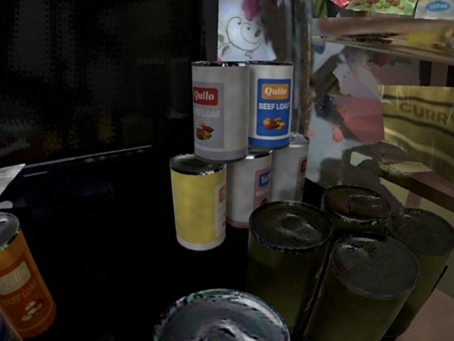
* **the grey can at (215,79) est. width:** 5.0 cm.
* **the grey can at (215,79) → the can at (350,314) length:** 19.2 cm.
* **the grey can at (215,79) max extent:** 8.9 cm.
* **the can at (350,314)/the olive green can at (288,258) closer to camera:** The can.
